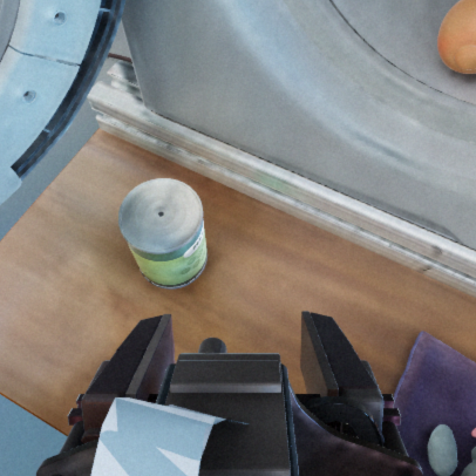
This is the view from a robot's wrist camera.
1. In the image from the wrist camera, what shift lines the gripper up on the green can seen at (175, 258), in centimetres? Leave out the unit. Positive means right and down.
-3.5, -1.2
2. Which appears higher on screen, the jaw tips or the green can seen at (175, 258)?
the green can seen at (175, 258)
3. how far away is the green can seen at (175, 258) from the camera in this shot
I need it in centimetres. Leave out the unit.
22.9
